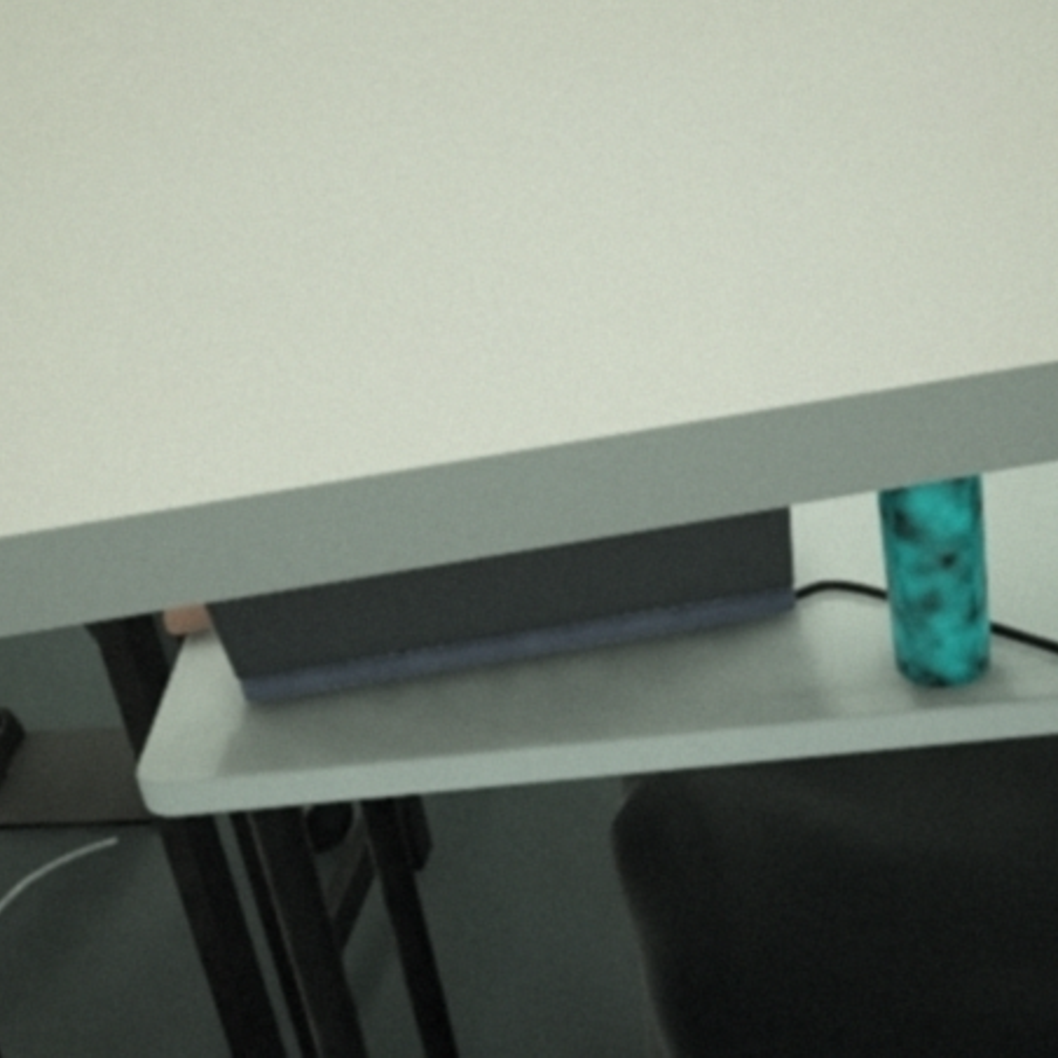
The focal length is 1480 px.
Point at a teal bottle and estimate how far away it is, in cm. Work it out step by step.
Pixel: (932, 586)
Opposite edges: (887, 585), (987, 579)
Size in pixels = √((987 − 887)² + (585 − 579)²) = 100 px
Actual size ≈ 4.4 cm
Distance from the camera = focal length × actual size / size in pixels = 1480 × 4.4 / 100 = 65.1 cm
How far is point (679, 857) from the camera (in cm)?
98.4
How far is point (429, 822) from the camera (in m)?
1.638
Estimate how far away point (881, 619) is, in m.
0.725
